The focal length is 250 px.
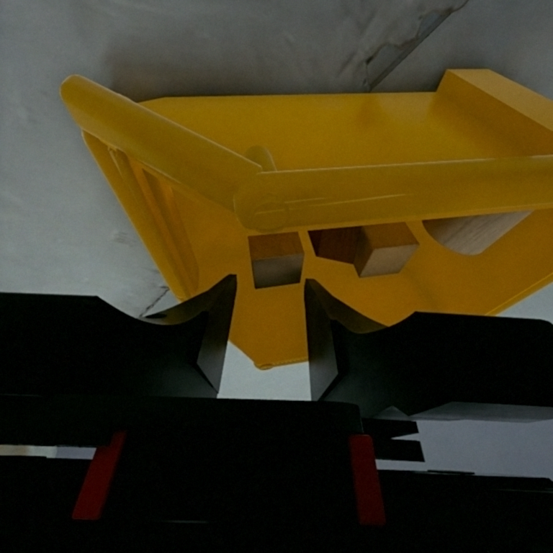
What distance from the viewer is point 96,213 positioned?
133mm

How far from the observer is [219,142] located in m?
0.076

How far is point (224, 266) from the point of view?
0.561 ft

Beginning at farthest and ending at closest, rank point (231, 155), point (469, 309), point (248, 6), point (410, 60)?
point (469, 309) > point (410, 60) > point (248, 6) > point (231, 155)

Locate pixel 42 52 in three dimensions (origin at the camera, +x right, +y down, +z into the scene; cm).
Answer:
(-7.7, -7.4, 8.2)

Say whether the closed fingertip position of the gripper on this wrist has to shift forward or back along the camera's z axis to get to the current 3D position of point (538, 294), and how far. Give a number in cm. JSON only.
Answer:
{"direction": "forward", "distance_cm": 19.3}

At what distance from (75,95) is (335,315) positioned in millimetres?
101

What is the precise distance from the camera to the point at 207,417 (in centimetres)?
2.8

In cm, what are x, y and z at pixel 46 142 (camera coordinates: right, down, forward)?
(-9.5, -5.6, 10.3)

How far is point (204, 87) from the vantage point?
9.6 centimetres

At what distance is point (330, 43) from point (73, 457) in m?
0.670

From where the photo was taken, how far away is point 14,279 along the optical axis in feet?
0.533

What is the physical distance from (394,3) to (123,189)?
115 mm

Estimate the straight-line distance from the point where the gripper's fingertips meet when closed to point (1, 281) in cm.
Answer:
17.7

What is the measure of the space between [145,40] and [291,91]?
0.054 metres

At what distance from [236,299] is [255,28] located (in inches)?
4.89

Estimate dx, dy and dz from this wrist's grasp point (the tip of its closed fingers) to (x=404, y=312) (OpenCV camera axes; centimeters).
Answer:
(8.5, 2.0, 0.8)

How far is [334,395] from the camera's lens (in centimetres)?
8.7

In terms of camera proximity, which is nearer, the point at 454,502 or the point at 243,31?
the point at 454,502

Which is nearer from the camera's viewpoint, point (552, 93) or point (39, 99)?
point (39, 99)

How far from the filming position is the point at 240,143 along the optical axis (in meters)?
0.076

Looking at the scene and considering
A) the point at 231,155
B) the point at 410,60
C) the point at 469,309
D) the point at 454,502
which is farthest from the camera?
the point at 469,309

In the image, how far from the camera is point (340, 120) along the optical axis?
0.291 ft

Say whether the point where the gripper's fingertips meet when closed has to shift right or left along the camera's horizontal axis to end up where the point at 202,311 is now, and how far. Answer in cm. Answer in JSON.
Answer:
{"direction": "left", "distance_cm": 2.2}

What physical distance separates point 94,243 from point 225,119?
0.117 meters

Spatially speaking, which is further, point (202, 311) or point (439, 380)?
point (202, 311)

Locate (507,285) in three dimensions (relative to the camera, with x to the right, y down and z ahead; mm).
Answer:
(109, 4, 117)
